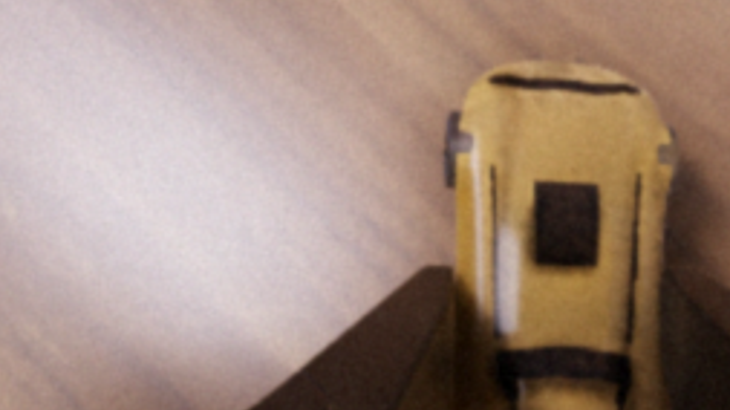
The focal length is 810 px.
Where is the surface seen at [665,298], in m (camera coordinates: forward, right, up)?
(0.100, 0.038, -0.012)

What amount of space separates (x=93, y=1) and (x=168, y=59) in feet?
0.053

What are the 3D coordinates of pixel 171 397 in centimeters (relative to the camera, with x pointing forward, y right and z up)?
(13.8, -3.0, -3.0)

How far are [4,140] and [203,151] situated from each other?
3.2 cm

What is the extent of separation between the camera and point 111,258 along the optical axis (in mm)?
140

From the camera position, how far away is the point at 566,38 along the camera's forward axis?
13.6cm

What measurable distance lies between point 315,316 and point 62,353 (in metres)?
0.040

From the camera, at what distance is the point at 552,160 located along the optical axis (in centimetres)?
10.6

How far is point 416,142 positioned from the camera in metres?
0.137

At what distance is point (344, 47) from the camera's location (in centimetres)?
13.8

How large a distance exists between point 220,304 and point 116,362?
18 mm

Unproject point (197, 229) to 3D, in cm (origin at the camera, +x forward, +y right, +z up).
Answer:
(13.9, -2.7, -0.4)

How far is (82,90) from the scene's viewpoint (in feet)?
0.464

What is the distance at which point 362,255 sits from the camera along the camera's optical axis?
137 millimetres

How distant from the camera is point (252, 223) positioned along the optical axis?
0.138 meters

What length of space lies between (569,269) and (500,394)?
1.8 cm

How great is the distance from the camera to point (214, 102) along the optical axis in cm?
14.0
